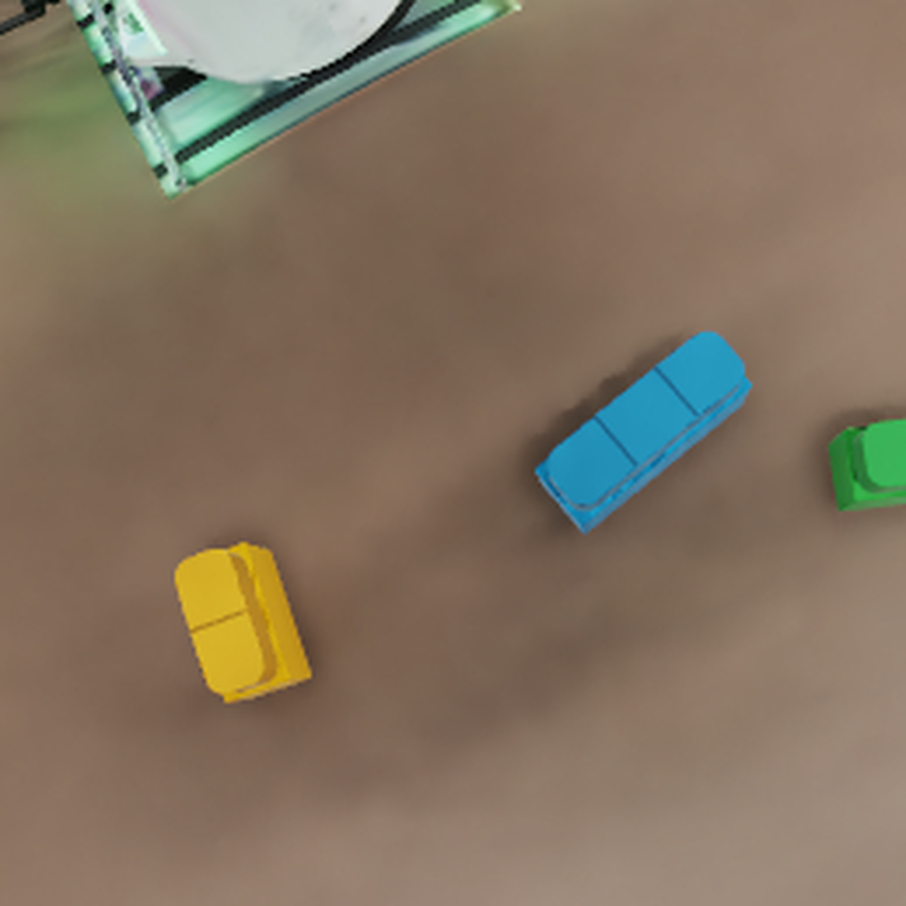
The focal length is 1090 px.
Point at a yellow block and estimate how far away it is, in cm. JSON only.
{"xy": [253, 620], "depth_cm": 43.6}
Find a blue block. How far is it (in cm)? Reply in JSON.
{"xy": [634, 459], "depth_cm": 43.4}
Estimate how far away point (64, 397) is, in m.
0.500
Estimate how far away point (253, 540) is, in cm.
49.3
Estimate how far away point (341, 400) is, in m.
0.497
